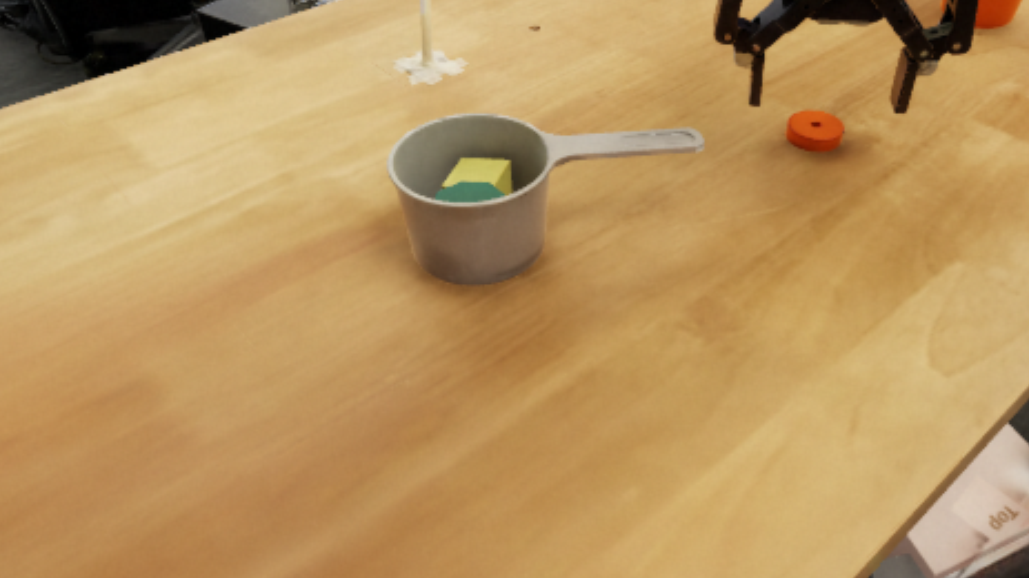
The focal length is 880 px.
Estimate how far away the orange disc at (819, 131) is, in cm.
57.1
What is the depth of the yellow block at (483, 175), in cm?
49.2
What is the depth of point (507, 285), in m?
0.472
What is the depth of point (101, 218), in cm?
51.5
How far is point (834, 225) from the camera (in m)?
0.513
